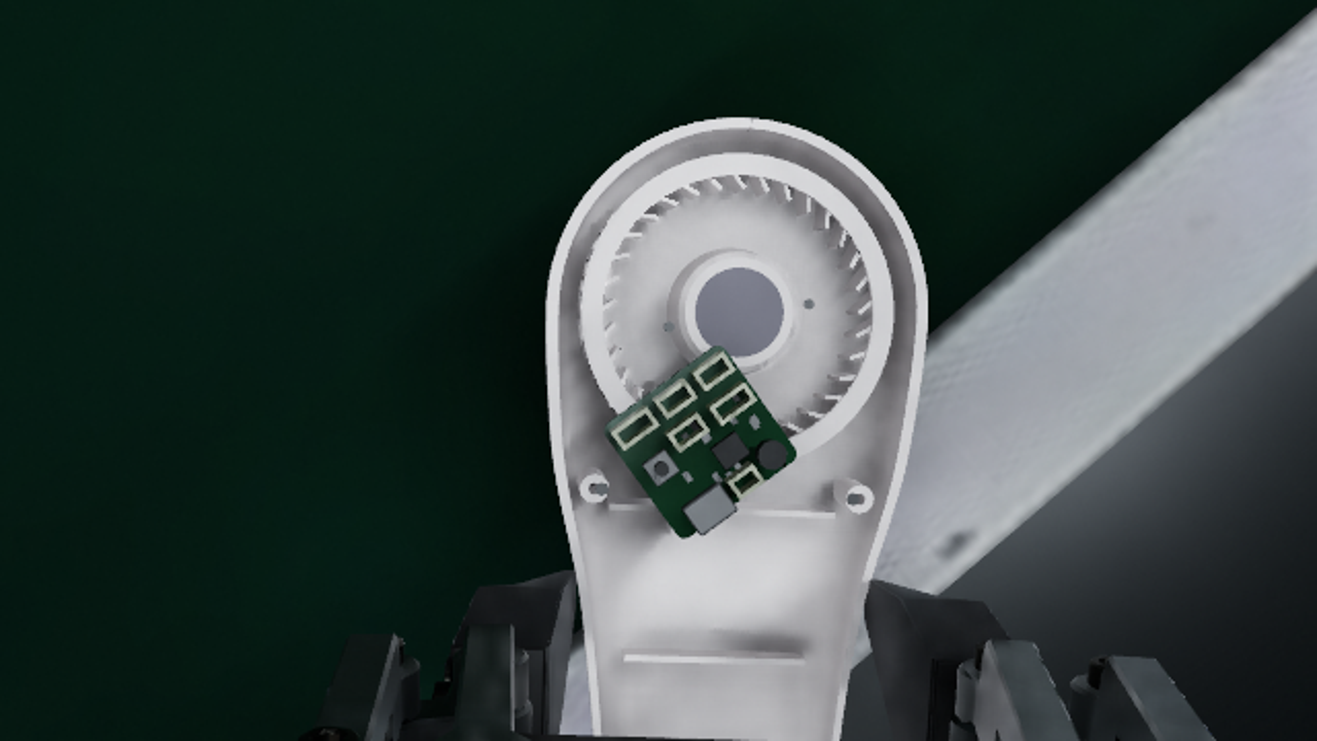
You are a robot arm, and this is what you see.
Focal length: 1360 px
Prompt: I'm wondering whether the green circuit module is less wide than 40 millimeters. (Y/N)
Response: Y

Prompt: The green circuit module — depth, in millimeters?
Response: 217 millimeters

